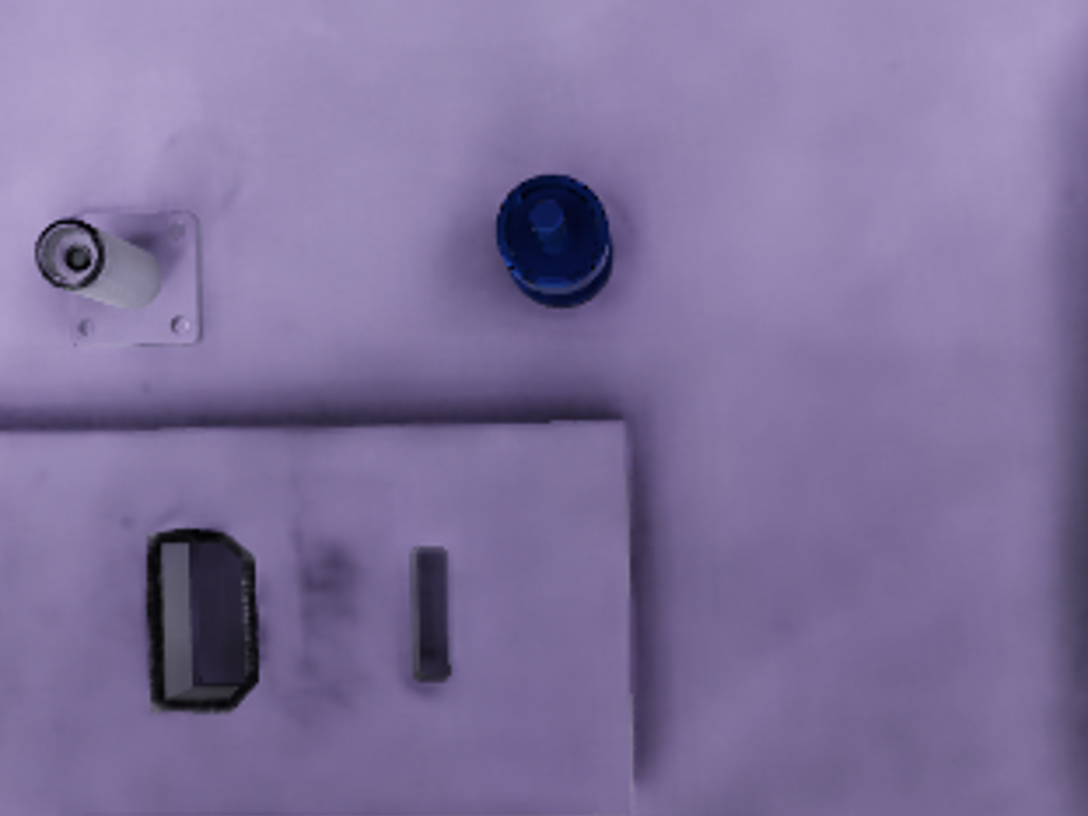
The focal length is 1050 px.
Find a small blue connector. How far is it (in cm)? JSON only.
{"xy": [544, 260], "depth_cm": 12.5}
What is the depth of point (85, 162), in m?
0.140
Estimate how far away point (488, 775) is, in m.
0.132
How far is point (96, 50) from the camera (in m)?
0.140
